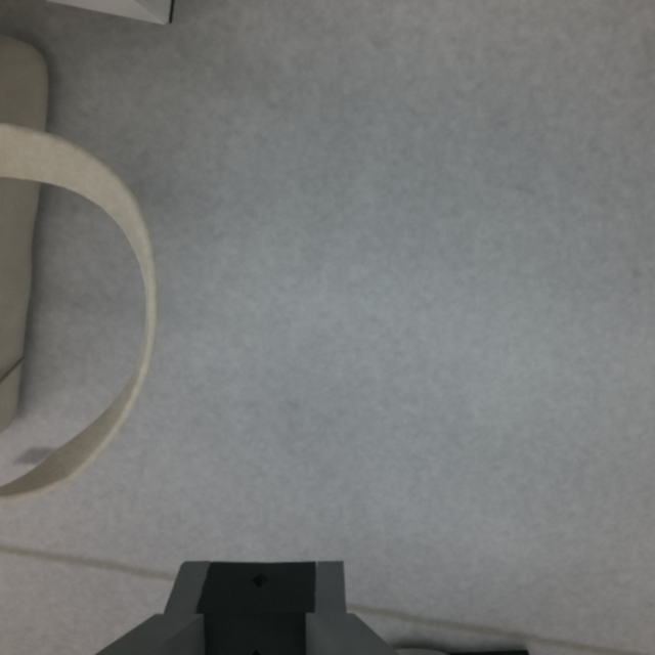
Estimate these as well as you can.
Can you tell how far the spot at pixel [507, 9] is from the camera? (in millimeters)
374 mm
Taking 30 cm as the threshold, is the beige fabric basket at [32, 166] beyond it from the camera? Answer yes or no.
no
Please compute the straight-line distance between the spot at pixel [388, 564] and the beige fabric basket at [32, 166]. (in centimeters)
34.2 cm
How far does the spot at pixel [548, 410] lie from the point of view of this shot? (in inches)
17.0 in
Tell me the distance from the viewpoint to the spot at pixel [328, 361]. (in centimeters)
42.4 cm
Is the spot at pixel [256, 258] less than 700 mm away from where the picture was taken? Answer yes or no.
yes
